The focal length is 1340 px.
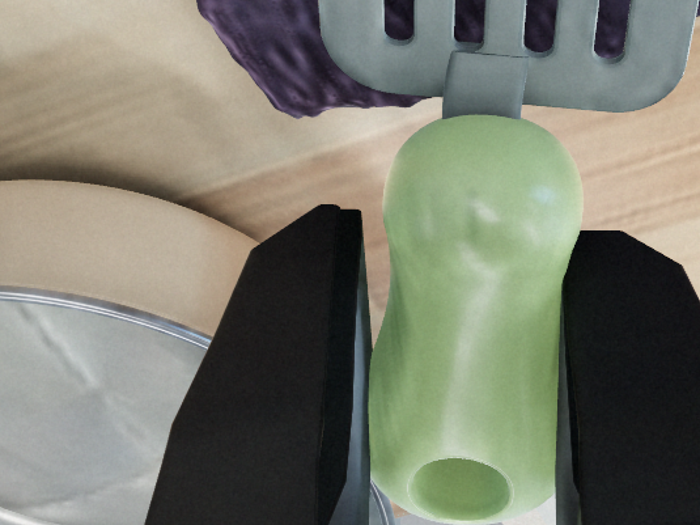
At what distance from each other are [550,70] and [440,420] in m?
0.034

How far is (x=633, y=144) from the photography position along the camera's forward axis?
0.580ft

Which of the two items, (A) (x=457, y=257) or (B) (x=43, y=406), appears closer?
(A) (x=457, y=257)

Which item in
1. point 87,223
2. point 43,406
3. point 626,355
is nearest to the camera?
point 626,355

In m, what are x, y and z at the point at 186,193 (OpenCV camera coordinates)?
(-0.022, -0.010, 0.188)

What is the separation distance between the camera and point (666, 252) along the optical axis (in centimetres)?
19.0

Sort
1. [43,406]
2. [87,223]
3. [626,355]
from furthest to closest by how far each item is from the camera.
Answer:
[43,406]
[87,223]
[626,355]

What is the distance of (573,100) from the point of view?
0.394 ft

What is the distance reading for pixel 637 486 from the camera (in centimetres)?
10.2

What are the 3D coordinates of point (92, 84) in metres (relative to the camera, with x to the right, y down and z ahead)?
(-0.033, -0.023, 0.176)

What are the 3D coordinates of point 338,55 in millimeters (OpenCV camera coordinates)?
(-1, -19, 121)

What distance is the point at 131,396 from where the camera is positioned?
21.5 cm

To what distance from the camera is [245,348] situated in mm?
116

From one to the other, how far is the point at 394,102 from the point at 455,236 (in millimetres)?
45

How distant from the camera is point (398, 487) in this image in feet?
0.438

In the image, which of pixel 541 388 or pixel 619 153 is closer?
pixel 541 388

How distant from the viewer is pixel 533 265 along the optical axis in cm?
11.7

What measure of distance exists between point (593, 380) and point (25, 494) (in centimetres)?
14.8

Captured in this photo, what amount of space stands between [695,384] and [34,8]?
99mm

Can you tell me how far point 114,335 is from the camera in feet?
0.676

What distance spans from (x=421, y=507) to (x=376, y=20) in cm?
4.9

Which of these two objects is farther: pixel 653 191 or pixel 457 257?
pixel 653 191

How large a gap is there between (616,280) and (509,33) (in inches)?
0.97
